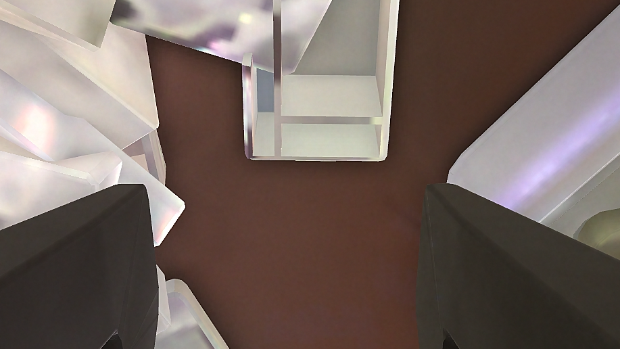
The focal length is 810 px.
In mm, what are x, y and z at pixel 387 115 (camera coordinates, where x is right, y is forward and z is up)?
(9, 95, 7)

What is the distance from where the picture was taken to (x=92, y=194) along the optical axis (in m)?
0.067

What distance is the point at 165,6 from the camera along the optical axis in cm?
8.9

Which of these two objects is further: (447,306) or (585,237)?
(585,237)

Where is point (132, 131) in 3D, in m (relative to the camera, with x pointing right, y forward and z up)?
(-0.019, 0.087, 0.005)

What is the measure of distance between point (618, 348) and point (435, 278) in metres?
0.036

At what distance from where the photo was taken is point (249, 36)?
0.302 ft

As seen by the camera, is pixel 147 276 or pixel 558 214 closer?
pixel 147 276

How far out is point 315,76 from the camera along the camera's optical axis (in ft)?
0.338

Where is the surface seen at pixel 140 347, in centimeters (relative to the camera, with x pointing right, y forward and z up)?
(-1.5, 7.1, -1.5)

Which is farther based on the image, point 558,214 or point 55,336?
point 558,214

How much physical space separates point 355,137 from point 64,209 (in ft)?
0.157

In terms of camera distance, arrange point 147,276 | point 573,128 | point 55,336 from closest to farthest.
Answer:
point 55,336 → point 147,276 → point 573,128

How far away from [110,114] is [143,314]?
23mm

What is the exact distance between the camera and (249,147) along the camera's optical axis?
0.317 ft

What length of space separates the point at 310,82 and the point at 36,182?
3.6 cm

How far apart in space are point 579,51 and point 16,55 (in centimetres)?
6.8

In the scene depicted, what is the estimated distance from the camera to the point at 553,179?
0.313 ft

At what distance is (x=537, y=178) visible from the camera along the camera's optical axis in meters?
0.096

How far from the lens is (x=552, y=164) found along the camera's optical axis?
0.313ft

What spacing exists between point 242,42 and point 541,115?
0.039m

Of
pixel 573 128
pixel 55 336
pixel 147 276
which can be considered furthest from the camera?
pixel 573 128

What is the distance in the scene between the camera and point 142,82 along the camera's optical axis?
0.090 meters
